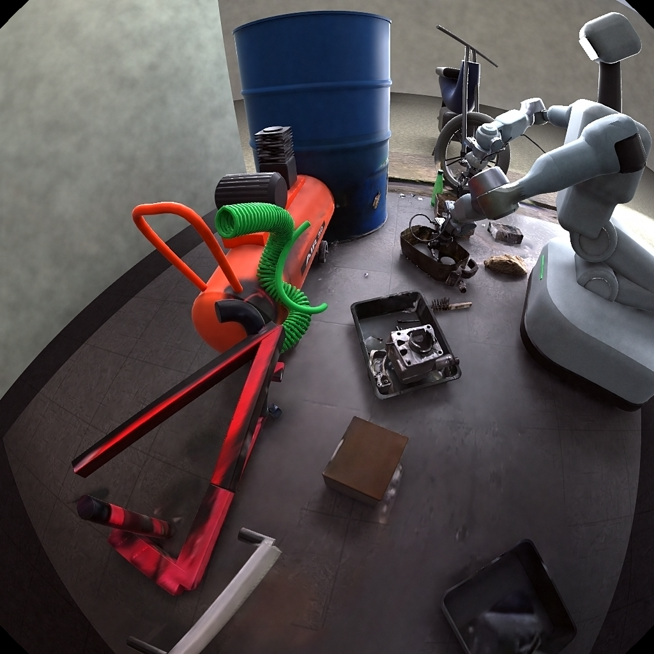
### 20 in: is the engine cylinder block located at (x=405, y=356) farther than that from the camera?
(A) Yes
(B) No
A

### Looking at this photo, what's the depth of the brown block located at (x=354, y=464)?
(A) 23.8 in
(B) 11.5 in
A

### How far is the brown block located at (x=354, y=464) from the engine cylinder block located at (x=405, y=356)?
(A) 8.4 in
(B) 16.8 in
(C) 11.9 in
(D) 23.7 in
C

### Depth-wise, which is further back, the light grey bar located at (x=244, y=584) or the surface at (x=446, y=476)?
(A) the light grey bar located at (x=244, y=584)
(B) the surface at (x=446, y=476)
B

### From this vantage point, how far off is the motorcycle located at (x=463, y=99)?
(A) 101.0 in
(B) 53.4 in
B

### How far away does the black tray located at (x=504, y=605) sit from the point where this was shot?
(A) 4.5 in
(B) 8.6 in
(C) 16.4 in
C

